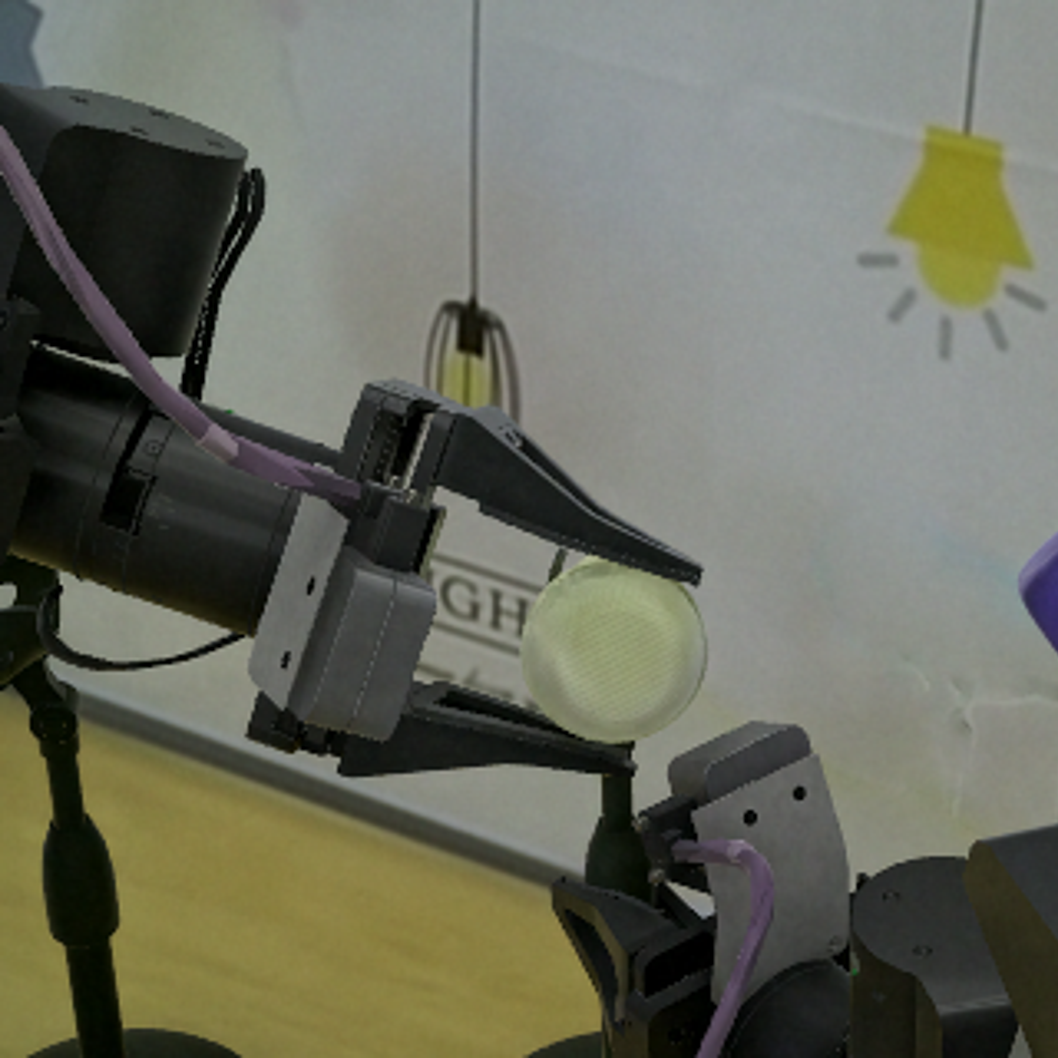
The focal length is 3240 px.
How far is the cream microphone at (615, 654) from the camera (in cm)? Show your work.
Actual size ≈ 5.3 cm
Endpoints: (523, 627), (700, 680)
Apparent size = √((700 − 523)² + (680 − 627)²) = 185 px
Depth = focal length × actual size / apparent size = 3240 × 5.3 / 185 = 92.8 cm
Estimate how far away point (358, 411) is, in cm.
86.5
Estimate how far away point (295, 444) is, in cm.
89.0
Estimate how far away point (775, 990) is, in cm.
103.3
